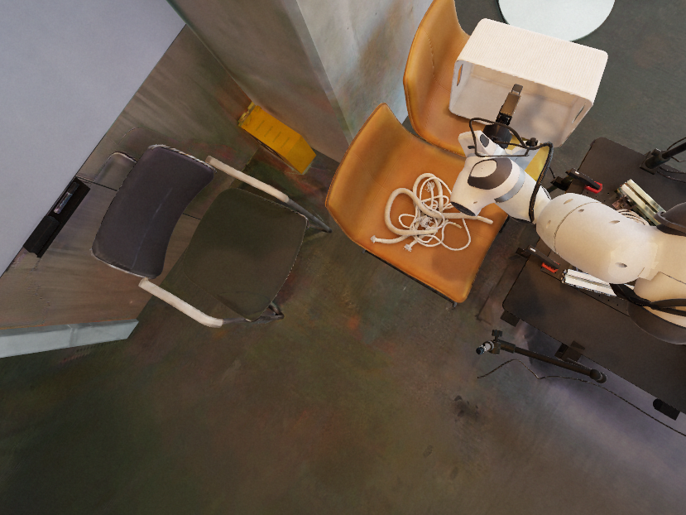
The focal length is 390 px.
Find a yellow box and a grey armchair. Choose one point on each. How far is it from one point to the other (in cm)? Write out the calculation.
Yellow box: pixel (272, 137), depth ≈ 192.9 cm
Grey armchair: pixel (146, 203), depth ≈ 142.9 cm
Difference in the image plane ≈ 51.0 cm
Depth difference = 192.9 - 142.9 = 50.0 cm
Total distance = √(difference in the image plane² + depth difference²) = √(51.0² + 50.0²) = 71.4 cm
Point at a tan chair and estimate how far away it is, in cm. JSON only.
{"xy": [395, 148], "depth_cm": 128.7}
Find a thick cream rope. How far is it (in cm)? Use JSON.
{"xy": [389, 227], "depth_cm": 130.2}
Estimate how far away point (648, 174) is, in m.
1.12
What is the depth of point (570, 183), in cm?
116.1
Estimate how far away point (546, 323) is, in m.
1.10
